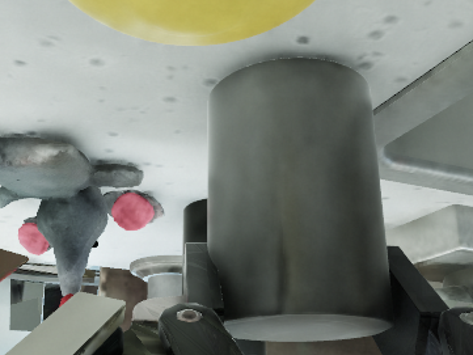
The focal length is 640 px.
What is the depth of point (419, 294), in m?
0.139
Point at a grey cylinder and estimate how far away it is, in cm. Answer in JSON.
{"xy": [267, 118], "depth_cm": 15.0}
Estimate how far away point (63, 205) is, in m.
0.219
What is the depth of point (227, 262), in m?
0.146
